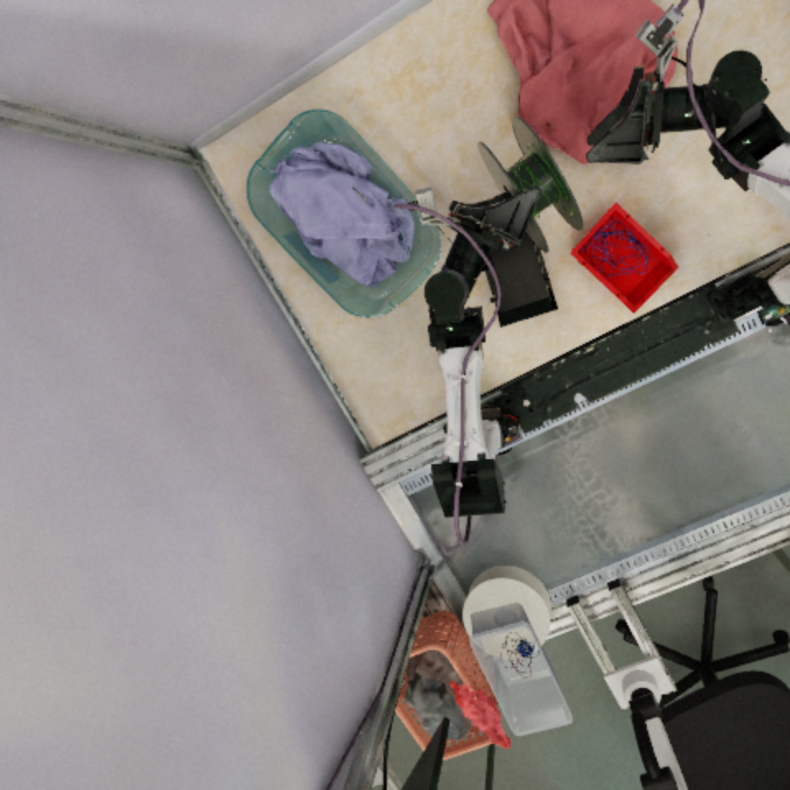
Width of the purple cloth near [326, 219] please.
18.5 cm

